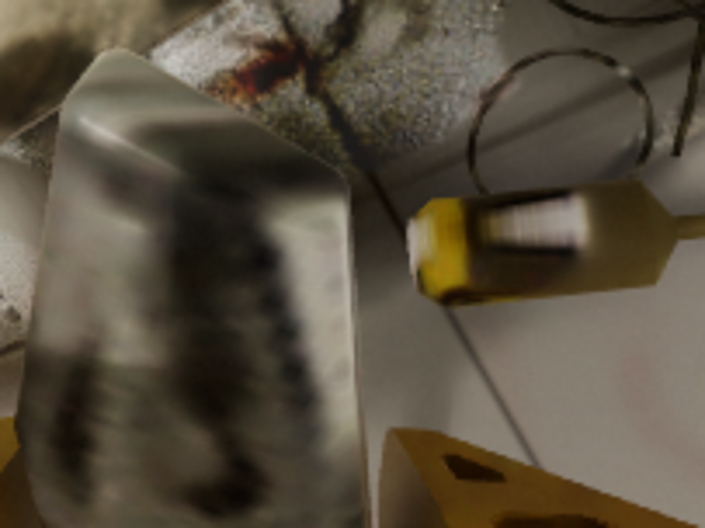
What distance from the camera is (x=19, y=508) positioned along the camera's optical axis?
0.084m

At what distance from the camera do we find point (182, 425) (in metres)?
0.074

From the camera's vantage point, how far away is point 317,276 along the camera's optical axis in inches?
2.43

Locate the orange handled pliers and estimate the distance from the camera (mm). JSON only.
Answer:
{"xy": [171, 408], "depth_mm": 73}

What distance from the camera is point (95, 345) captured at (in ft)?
0.225

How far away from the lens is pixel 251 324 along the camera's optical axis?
65 mm

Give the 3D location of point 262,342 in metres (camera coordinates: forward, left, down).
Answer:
(0.067, 0.008, 0.006)

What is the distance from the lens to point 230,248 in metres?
0.060

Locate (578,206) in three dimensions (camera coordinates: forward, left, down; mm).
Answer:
(272, -69, -21)

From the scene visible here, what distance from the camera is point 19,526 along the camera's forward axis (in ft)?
0.278

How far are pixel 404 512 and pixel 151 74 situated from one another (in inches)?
2.21

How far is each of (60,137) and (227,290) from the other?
0.018 m

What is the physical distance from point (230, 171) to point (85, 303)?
0.019 meters

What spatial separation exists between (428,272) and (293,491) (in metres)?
0.206

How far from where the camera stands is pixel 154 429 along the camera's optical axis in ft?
0.247
